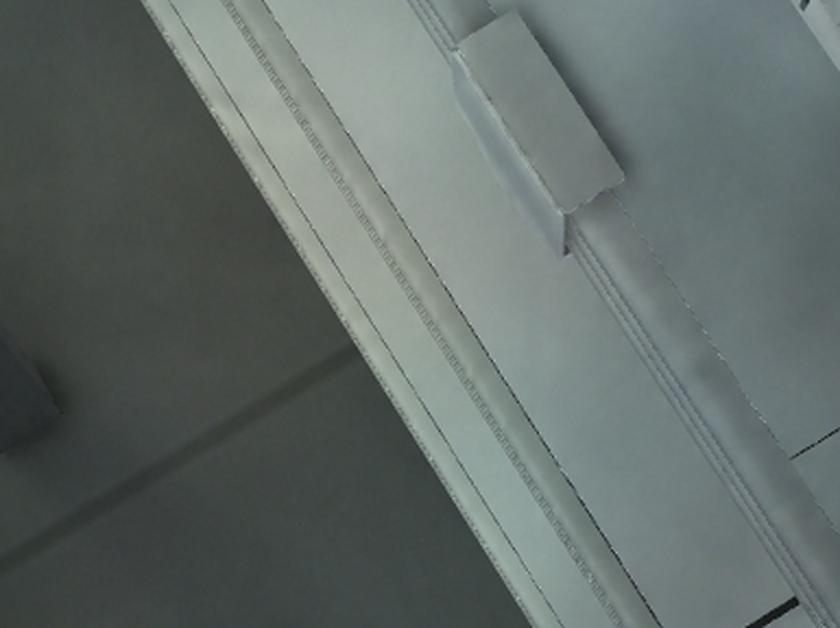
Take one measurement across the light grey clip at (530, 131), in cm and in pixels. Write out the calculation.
Real span ~ 6.0 cm
Edges: (469, 37), (580, 206)
Apparent span = sqrt((580 - 469)**2 + (206 - 37)**2) = 202 px
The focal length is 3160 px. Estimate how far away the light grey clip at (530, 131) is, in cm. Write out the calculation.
Depth = focal length * real span / apparent span = 3160 * 6.0 / 202 = 93.9 cm
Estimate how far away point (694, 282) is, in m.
0.907
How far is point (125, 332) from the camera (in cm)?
224.2
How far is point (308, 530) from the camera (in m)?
2.197
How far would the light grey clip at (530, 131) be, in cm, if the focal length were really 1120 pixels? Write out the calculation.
Depth = focal length * real span / apparent span = 1120 * 6.0 / 202 = 33.3 cm
